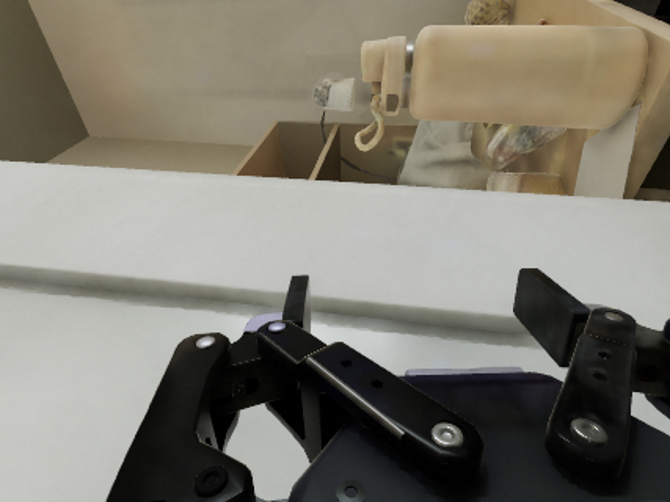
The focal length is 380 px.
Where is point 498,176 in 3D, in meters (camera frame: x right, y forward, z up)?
(0.222, 0.512, 0.101)

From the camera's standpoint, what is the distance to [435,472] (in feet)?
0.213

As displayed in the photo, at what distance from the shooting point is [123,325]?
8.97 inches

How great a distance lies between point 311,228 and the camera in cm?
27.3

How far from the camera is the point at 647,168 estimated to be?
36.3 centimetres

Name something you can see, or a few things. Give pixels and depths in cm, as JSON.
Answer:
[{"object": "beige water bottle", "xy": [518, 83], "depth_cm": 35.9}]

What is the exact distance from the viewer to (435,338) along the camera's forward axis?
213 mm

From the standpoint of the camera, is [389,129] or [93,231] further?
[389,129]

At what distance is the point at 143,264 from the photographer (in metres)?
0.249

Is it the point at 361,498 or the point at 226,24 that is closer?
the point at 361,498

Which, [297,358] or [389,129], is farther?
[389,129]

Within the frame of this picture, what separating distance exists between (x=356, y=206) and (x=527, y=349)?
152 millimetres

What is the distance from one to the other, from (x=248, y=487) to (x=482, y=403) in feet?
0.170

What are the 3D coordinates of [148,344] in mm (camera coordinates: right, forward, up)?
(-106, 217, -53)

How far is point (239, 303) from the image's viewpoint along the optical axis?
0.780 ft

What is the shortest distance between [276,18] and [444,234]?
1.742 meters

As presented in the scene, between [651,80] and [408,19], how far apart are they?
147.6 cm

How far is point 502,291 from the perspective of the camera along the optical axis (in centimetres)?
22.0
